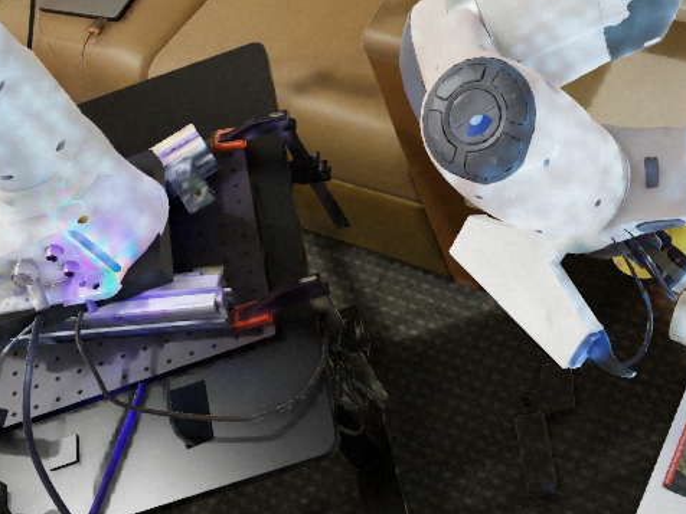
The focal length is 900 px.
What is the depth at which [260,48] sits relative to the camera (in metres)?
1.203

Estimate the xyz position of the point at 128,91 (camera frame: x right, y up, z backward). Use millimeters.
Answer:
(-287, 223, -1234)

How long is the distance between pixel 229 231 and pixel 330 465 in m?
0.762

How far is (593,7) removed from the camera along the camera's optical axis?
522 mm

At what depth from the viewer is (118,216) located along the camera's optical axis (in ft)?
3.000

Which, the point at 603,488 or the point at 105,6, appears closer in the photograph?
the point at 603,488

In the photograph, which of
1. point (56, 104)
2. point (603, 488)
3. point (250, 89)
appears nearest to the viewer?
point (56, 104)

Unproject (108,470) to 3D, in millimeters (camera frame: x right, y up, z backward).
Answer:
(-232, -211, -913)

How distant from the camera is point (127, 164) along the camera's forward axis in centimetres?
94.0

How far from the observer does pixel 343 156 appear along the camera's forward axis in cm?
152.1

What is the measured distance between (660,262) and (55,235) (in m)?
0.560

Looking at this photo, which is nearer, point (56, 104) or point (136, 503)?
point (56, 104)

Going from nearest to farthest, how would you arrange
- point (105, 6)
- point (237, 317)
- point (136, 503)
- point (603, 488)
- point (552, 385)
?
point (136, 503) → point (237, 317) → point (603, 488) → point (552, 385) → point (105, 6)

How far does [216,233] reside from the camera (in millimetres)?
1034

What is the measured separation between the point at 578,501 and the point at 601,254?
0.945 meters

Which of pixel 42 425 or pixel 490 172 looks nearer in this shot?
pixel 490 172

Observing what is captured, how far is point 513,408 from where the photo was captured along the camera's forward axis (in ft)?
5.290

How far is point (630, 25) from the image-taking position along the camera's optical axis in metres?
0.525

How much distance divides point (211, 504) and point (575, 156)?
1.343 meters

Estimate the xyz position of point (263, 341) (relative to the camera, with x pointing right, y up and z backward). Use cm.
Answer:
(-8.3, -8.8, -94.4)

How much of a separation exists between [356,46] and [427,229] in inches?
13.40

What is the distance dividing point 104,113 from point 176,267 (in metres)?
0.313

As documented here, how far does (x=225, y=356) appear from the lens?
952 mm
